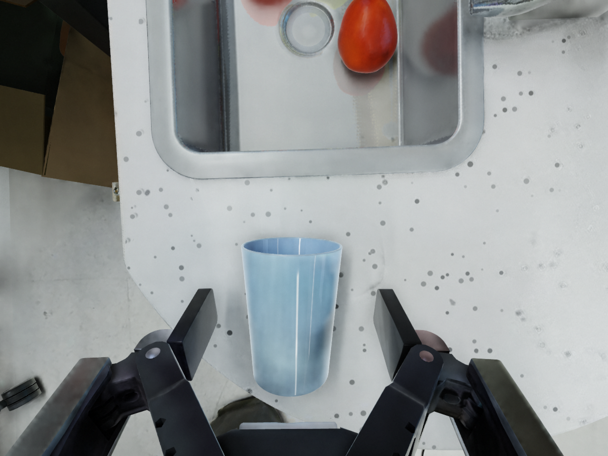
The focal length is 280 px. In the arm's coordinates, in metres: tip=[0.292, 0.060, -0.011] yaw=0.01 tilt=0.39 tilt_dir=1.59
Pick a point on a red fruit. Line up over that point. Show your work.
Red fruit: pixel (376, 43)
Where the gripper would land: (295, 288)
Gap right in the image ≈ 0.053 m
Gap up in the image ≈ 0.156 m
Image right, in the arm's axes = (cos(yaw), sin(yaw)) = (cos(0.01), sin(0.01)) = (1.000, 0.010)
Image up, in the arm's axes = (-sin(yaw), cos(yaw)) = (-0.010, 1.000)
Move = gap right × image right + gap up × image up = 0.053 × (1.000, 0.010) + 0.156 × (-0.010, 1.000) = (0.051, 0.157) m
Target = tip + move = (0.292, 0.060) + (0.051, 0.157) = (0.343, 0.217) m
Distance to move = √(0.051² + 0.157²) = 0.165 m
Lined up before moving (within 0.02 m)? 0.165 ≥ 0.02, so no
